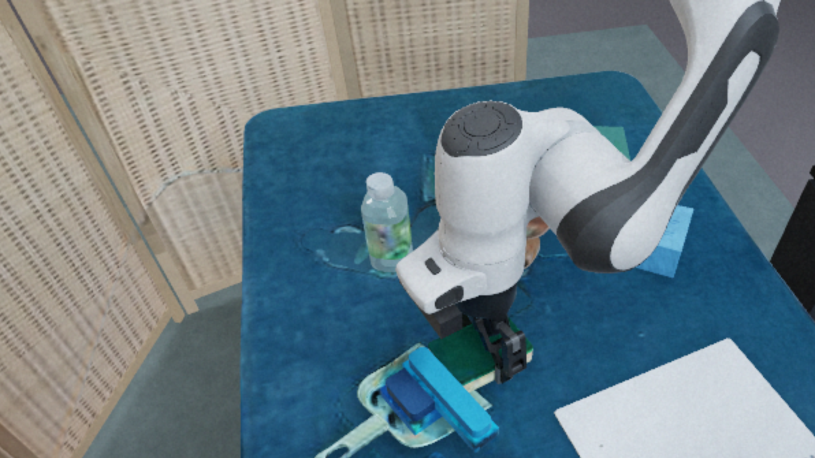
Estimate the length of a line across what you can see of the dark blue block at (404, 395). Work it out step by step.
True size ~ 7.2 cm
Opposite edges: (389, 377), (430, 425)
Apparent size = sqrt((430 - 389)**2 + (425 - 377)**2) = 63 px
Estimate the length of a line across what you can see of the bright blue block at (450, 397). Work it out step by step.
True size ~ 13.8 cm
Opposite edges: (410, 352), (489, 442)
Apparent size = sqrt((489 - 410)**2 + (442 - 352)**2) = 120 px
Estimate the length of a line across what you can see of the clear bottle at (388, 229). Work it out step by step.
True size ~ 5.9 cm
Opposite edges: (365, 233), (410, 226)
Apparent size = sqrt((410 - 365)**2 + (233 - 226)**2) = 46 px
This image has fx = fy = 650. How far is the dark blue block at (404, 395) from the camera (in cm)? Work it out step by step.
Depth = focal length * true size / apparent size = 650 * 7.2 / 63 = 74.3 cm
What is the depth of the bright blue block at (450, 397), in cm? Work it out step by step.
Depth = focal length * true size / apparent size = 650 * 13.8 / 120 = 74.8 cm
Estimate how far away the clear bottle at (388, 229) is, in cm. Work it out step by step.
Depth = focal length * true size / apparent size = 650 * 5.9 / 46 = 83.4 cm
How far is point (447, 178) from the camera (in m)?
0.564
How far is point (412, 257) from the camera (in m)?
0.658
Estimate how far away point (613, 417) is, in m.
0.767
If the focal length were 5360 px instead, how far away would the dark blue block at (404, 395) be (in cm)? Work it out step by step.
Depth = focal length * true size / apparent size = 5360 * 7.2 / 63 = 612.6 cm
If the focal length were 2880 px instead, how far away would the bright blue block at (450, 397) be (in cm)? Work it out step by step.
Depth = focal length * true size / apparent size = 2880 * 13.8 / 120 = 331.2 cm
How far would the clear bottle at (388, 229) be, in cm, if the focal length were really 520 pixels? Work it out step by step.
Depth = focal length * true size / apparent size = 520 * 5.9 / 46 = 66.7 cm
